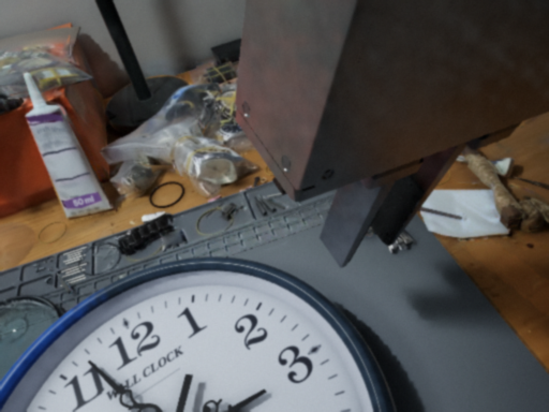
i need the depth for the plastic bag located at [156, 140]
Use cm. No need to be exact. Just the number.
42

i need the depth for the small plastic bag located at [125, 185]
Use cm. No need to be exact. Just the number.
42

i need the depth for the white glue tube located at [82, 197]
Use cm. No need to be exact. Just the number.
41

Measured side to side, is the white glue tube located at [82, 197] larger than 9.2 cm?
no

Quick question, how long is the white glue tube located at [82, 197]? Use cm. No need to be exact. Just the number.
12

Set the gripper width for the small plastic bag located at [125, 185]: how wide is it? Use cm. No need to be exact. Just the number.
3

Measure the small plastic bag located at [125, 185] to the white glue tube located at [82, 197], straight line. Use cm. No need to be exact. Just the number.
4

